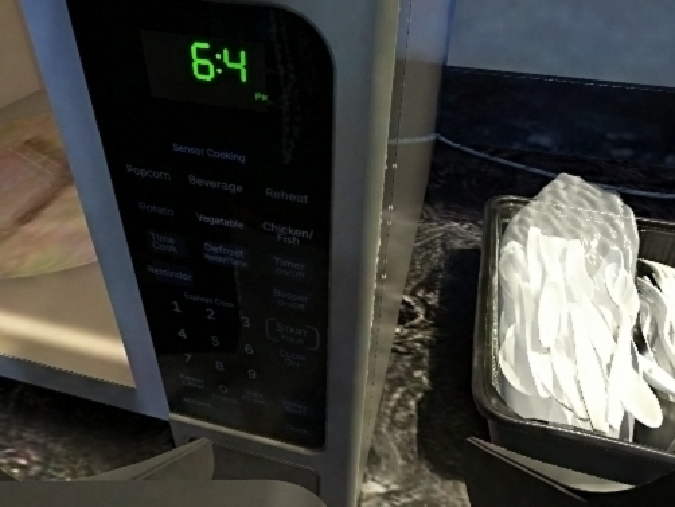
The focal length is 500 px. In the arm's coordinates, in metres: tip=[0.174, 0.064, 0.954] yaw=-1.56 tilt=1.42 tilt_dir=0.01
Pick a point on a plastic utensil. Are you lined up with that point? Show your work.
Plastic utensil: pixel (663, 328)
Where the gripper would land if lowered straight down: below the image
Offset right in the image ≈ 0.253 m
Offset up in the image ≈ 0.181 m
Image right, in the arm's axes = (cos(yaw), sin(yaw)) = (cos(-1.56), sin(-1.56)) = (0.011, -1.000)
Image up, in the arm's axes = (-sin(yaw), cos(yaw)) = (1.000, 0.011)
Move = offset right · image right + offset up · image up = 0.253 · (0.011, -1.000) + 0.181 · (1.000, 0.011) = (0.184, -0.251) m
Goal = tip + move = (0.174, 0.064) + (0.184, -0.251) = (0.358, -0.187) m
Distance to move = √(0.184² + (-0.251)²) = 0.311 m
Lined up (within 0.02 m)? 0.311 ≥ 0.02, so no
